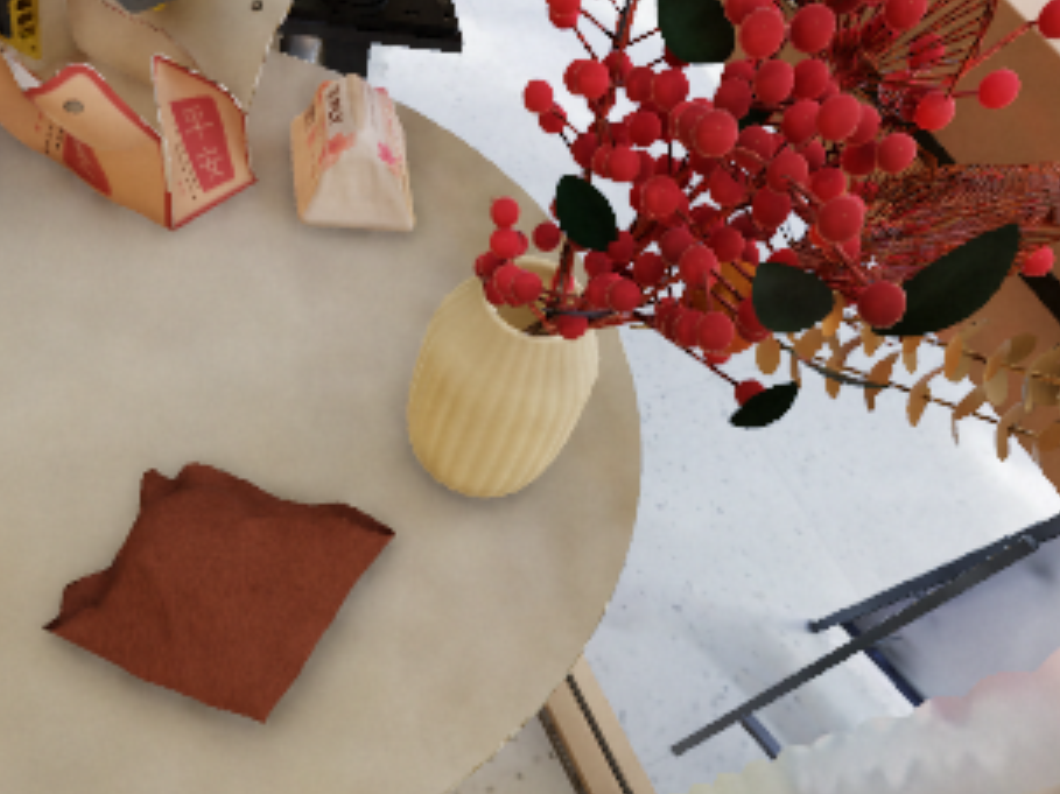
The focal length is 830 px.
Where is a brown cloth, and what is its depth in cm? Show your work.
Location: (197, 627)
Edge pixels: (129, 532), (323, 633)
Apparent span = √((323 − 129)² + (633 − 532)²) = 219 px
Actual span ≈ 12.1 cm
Depth = focal length × actual span / apparent span = 830 × 12.1 / 219 = 45.9 cm
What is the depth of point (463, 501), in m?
0.57
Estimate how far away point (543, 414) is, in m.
0.49
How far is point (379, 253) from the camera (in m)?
0.66
